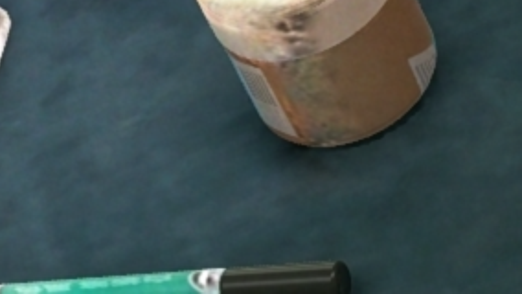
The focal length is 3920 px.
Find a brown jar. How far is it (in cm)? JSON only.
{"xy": [344, 105], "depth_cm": 144.4}
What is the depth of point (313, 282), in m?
1.398
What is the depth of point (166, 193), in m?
1.483
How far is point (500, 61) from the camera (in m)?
1.459
